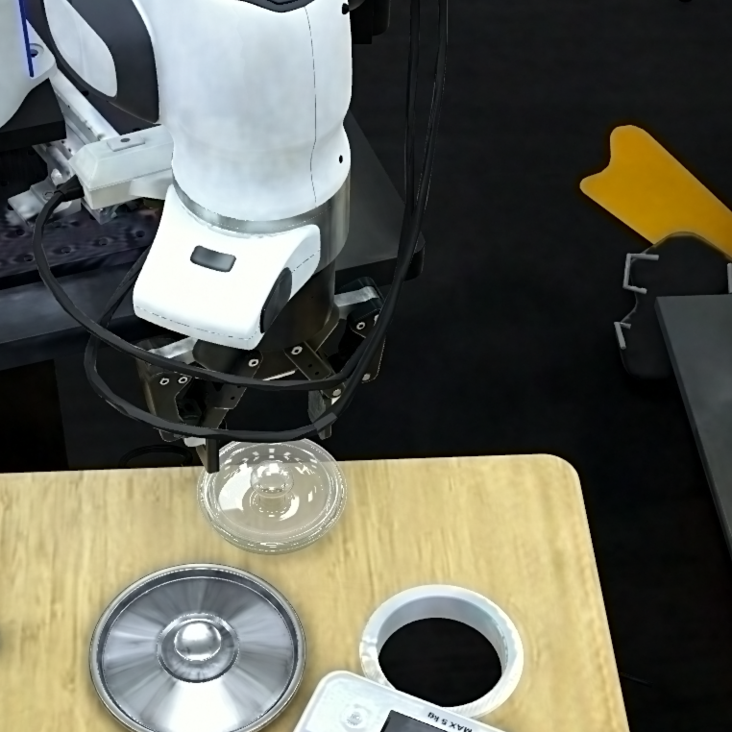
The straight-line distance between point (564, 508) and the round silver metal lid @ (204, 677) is 24.7 centimetres.
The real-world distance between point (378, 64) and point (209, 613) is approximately 165.0 centimetres.
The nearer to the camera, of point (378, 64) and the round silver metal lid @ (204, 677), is the round silver metal lid @ (204, 677).
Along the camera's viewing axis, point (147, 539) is 105.9 centimetres out.
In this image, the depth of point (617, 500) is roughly 203.8 centimetres.
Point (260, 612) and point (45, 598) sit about 12.4 centimetres from each other.
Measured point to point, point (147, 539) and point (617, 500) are 106.4 centimetres apart.
